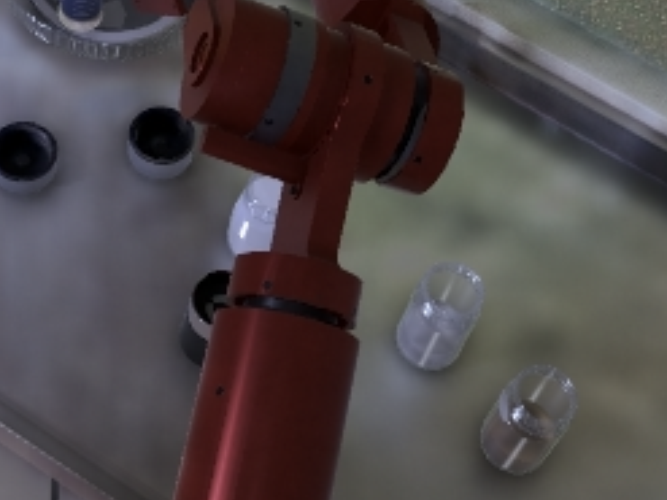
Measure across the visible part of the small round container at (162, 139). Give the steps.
Actual size ≈ 6.0 cm
Endpoints: (162, 106), (162, 177)
Size in pixels = 177 - 106 = 71 px
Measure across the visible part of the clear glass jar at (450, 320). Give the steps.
Actual size ≈ 5.0 cm
Endpoints: (410, 300), (472, 331)
Size in pixels = √((472 - 410)² + (331 - 300)²) = 69 px
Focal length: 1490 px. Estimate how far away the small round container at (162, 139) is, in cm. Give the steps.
Distance from the camera = focal length · actual size / size in pixels = 1490 · 6.0 / 71 = 125.9 cm
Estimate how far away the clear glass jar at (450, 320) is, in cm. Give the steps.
Distance from the camera = focal length · actual size / size in pixels = 1490 · 5.0 / 69 = 108.0 cm
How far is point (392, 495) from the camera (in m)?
1.08
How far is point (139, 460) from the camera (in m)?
1.07
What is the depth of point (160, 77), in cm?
126.7
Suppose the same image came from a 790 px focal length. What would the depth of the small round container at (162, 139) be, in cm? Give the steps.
Distance from the camera = focal length · actual size / size in pixels = 790 · 6.0 / 71 = 66.8 cm
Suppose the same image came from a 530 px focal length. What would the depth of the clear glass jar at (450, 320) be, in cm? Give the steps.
Distance from the camera = focal length · actual size / size in pixels = 530 · 5.0 / 69 = 38.4 cm
